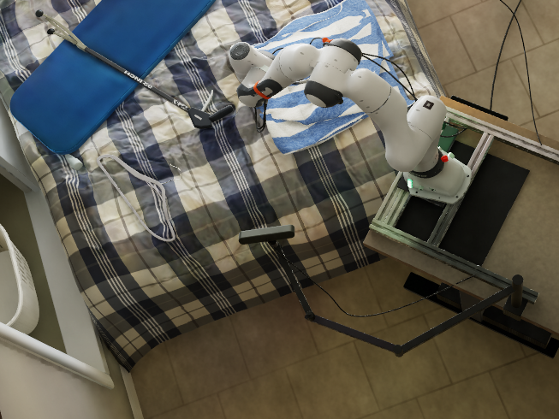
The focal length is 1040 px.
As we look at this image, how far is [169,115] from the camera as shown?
12.750ft

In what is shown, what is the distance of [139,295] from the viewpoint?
384.0cm

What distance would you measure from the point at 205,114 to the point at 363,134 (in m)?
0.583

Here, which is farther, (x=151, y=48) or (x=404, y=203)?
(x=151, y=48)

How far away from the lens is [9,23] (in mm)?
4184

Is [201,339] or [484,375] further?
[201,339]

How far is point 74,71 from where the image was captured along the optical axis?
402.7cm

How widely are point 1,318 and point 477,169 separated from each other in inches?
78.05

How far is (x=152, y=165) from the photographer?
12.582 ft

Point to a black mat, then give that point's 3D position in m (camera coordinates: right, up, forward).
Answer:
[468,227], at (0.623, -0.061, 3.485)

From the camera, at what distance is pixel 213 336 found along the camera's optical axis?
4.331m

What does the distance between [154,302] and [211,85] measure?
84.2cm

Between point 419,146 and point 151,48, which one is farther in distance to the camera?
point 151,48

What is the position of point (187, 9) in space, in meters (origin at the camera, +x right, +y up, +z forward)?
(-0.357, 0.772, 4.011)

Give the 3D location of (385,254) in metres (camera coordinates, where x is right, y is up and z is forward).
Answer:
(0.356, -0.151, 3.527)

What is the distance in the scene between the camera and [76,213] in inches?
150.18

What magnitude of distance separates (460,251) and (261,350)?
3.732 feet

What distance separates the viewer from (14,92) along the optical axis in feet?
13.305
